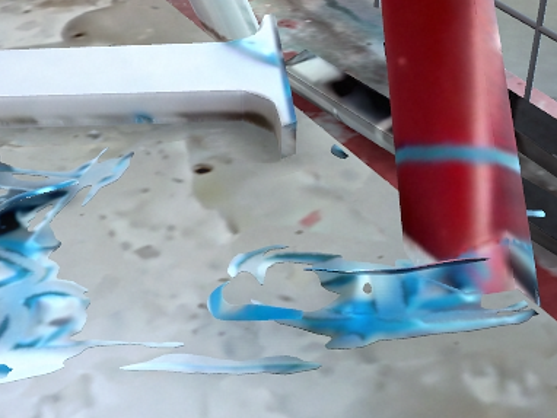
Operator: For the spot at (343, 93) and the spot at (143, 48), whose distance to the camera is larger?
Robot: The more distant is the spot at (343, 93).
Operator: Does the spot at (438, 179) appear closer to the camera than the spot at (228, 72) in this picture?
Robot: yes
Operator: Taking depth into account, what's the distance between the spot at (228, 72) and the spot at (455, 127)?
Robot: Around 11.8 centimetres.
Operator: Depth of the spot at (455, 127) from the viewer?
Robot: 39.1 centimetres or so.
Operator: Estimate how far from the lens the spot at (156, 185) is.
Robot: About 41.4 centimetres from the camera.
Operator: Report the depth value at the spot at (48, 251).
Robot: It's roughly 37.7 centimetres from the lens.
